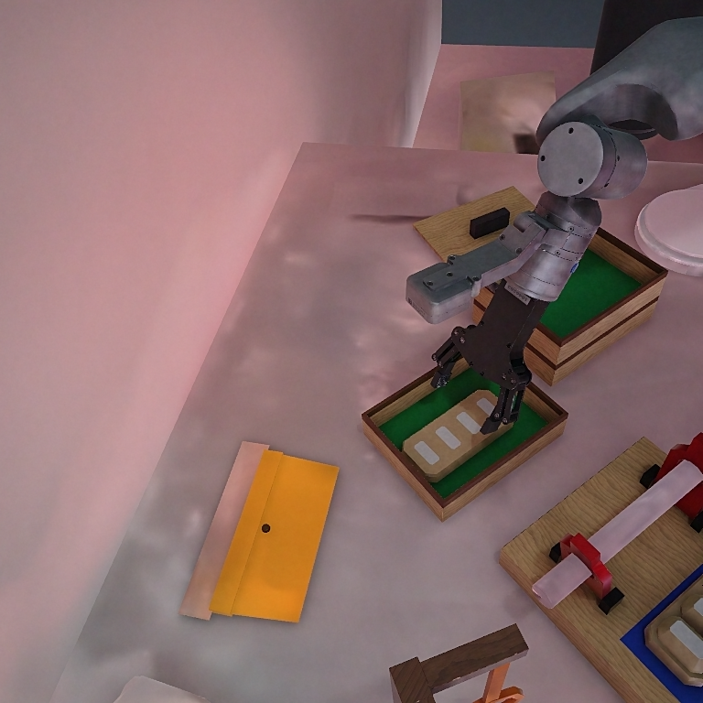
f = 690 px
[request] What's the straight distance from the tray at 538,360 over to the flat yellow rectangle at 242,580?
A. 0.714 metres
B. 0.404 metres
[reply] B. 0.404 metres
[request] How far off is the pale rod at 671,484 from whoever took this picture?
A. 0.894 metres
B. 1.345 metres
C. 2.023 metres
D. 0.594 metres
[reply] D. 0.594 metres
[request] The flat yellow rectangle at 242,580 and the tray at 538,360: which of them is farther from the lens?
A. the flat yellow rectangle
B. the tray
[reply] B. the tray
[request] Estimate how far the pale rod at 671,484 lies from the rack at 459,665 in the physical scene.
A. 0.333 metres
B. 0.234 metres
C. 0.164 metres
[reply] A. 0.333 metres
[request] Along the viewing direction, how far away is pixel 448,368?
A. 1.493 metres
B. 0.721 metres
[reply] B. 0.721 metres
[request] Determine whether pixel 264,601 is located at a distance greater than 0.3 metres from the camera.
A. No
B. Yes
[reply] B. Yes
